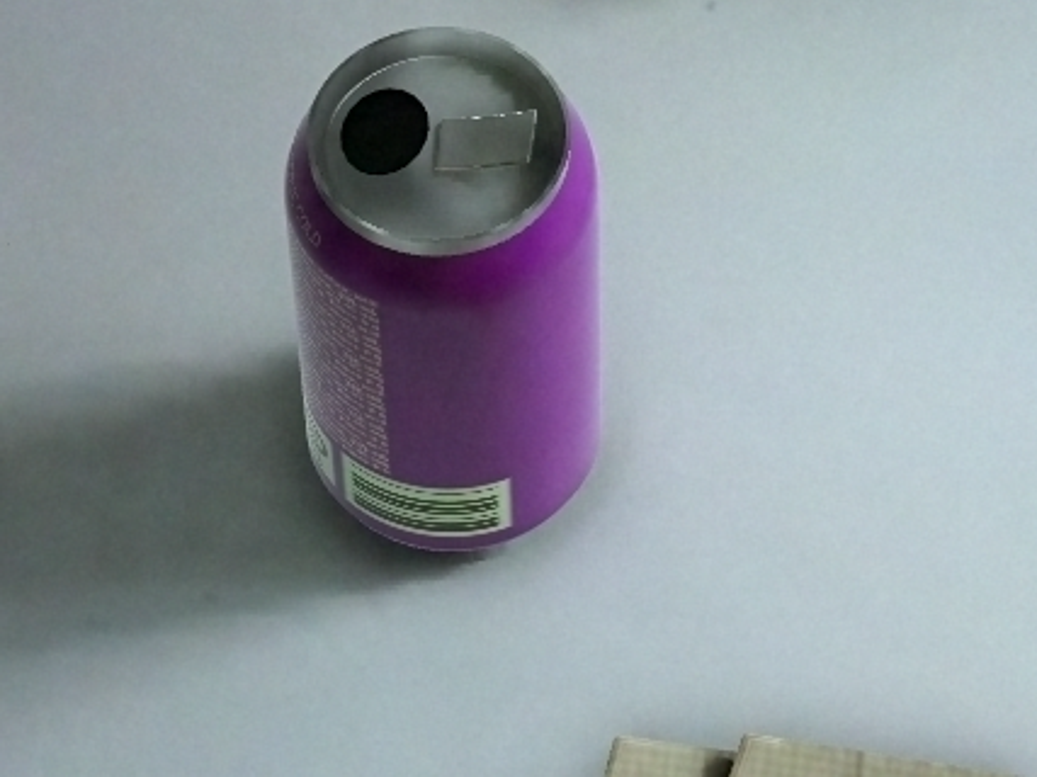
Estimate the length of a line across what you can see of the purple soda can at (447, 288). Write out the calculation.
Real span ≈ 6.4 cm
Endpoints: (294, 291), (599, 286)
Span in pixels = √((599 - 294)² + (291 - 286)²) = 305 px
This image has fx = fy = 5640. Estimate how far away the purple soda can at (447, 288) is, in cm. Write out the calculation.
Depth = focal length · real span / span in pixels = 5640 · 6.4 / 305 = 118.3 cm
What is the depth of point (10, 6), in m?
1.329
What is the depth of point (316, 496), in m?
1.259
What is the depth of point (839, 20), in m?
1.337
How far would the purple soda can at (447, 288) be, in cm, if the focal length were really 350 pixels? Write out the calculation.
Depth = focal length · real span / span in pixels = 350 · 6.4 / 305 = 7.3 cm
